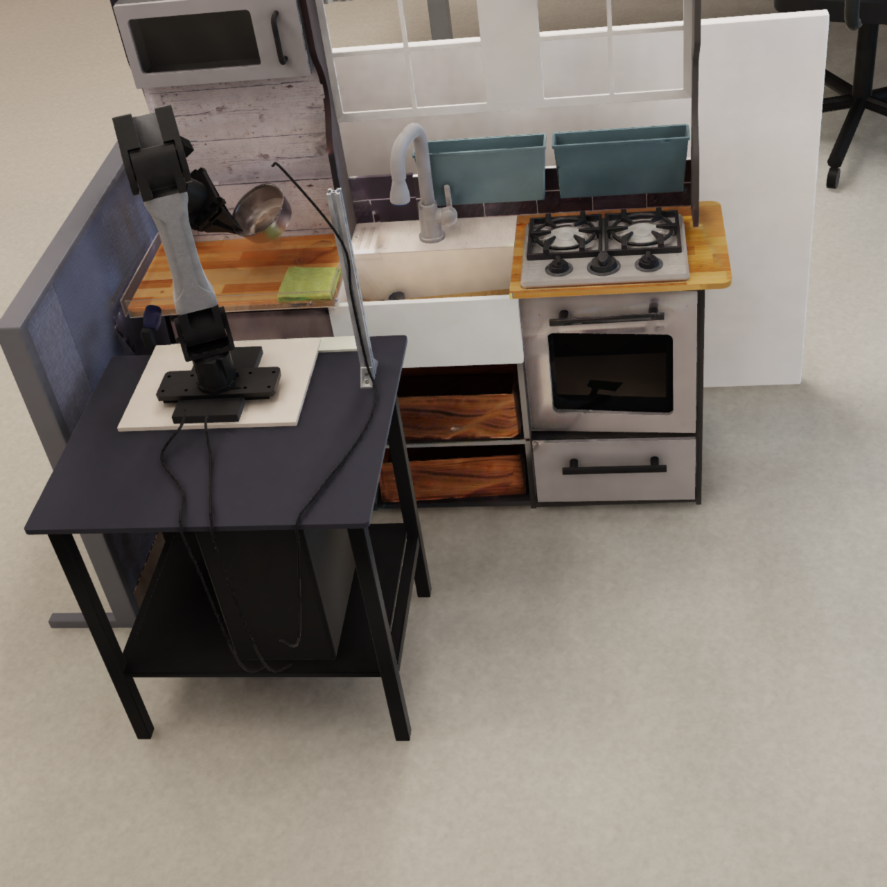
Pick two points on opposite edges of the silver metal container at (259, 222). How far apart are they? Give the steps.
Actual span ≈ 11.7 cm
Opposite edges: (240, 236), (283, 193)
Span in the image = √((283 - 240)² + (236 - 193)²) = 61 px
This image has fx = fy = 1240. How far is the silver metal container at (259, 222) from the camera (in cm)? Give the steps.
Distance from the camera = focal length · actual span / span in the image = 1240 · 11.7 / 61 = 237.8 cm
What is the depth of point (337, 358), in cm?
211.2
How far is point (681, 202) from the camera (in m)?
2.35
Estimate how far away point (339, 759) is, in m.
2.11
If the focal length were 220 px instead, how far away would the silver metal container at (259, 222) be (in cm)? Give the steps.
Distance from the camera = focal length · actual span / span in the image = 220 · 11.7 / 61 = 42.2 cm
